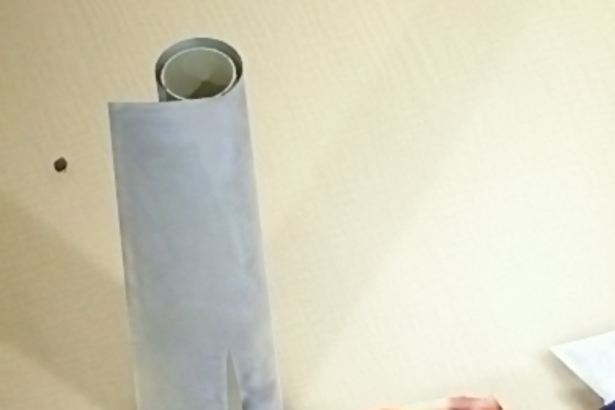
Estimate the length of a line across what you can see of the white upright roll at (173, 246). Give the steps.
Real span ≈ 7.4 cm
Opposite edges: (122, 252), (262, 238)
Span in pixels = √((262 - 122)² + (252 - 238)²) = 141 px
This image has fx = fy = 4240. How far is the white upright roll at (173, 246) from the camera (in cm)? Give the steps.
Distance from the camera = focal length · real span / span in pixels = 4240 · 7.4 / 141 = 222.5 cm
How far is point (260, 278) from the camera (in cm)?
226.0
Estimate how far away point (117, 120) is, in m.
2.148
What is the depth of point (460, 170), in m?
2.487
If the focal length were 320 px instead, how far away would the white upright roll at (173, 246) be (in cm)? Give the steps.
Distance from the camera = focal length · real span / span in pixels = 320 · 7.4 / 141 = 16.8 cm
